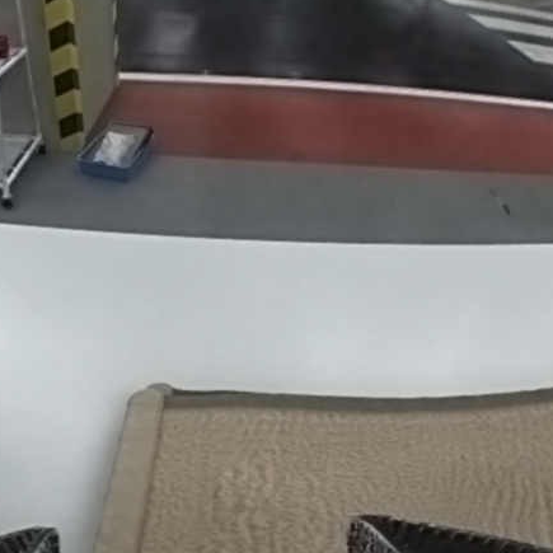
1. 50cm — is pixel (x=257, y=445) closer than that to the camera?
Yes.
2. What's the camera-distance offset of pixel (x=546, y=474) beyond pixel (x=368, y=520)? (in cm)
12.5cm.
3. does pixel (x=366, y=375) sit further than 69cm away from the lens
No.
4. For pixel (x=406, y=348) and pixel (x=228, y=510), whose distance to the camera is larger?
Pixel (x=406, y=348).
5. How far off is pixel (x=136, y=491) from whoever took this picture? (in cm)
20.1cm.
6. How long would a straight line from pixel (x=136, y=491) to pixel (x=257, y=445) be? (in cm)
5.8cm.
